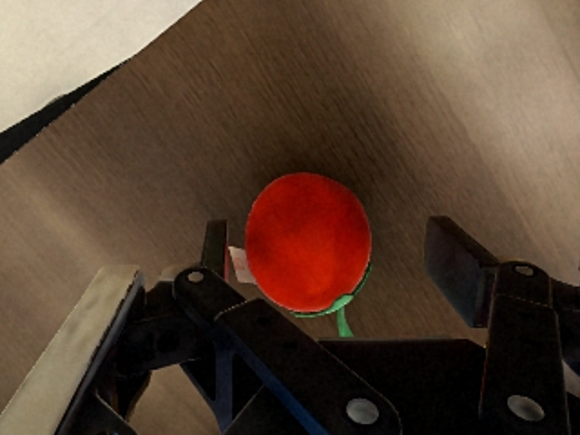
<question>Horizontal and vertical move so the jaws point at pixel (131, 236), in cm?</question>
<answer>8.4 left / 1.9 down</answer>
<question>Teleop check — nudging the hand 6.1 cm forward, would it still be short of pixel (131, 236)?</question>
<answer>no</answer>
